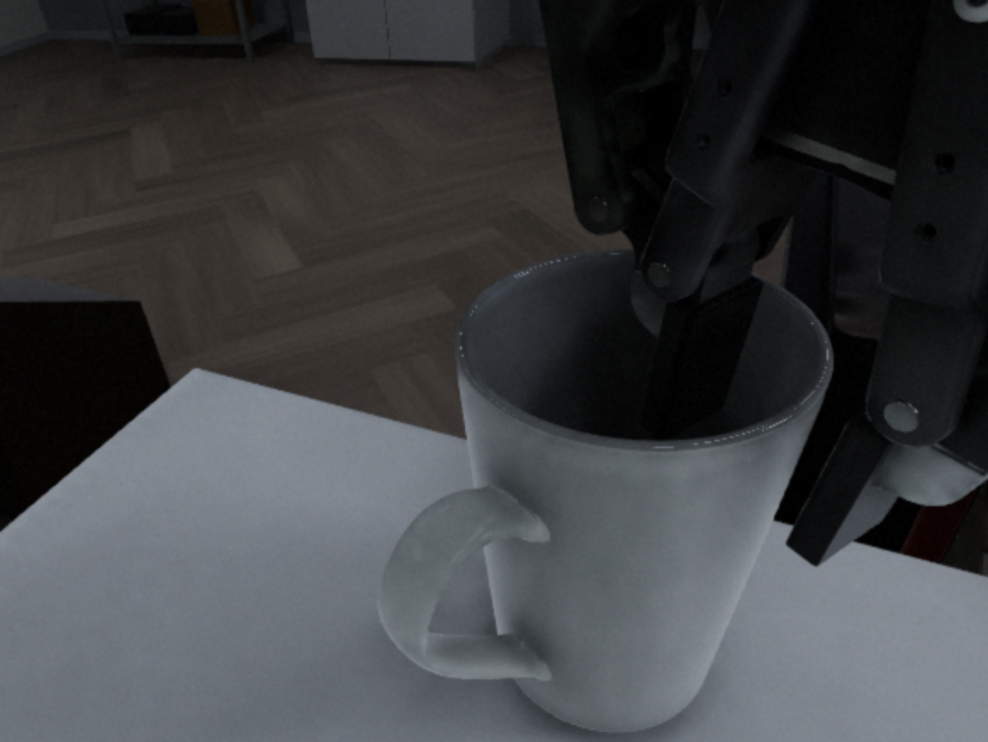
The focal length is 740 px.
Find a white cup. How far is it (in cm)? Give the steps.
Location: (606, 595)
Edges: (465, 425), (765, 536)
Span in the image = √((765 - 465)² + (536 - 425)²) = 320 px
True span ≈ 7.4 cm
Distance from the camera = focal length × true span / span in the image = 740 × 7.4 / 320 = 17.1 cm
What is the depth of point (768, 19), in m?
0.100
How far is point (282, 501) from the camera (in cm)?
32.9
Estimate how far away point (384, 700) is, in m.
0.249
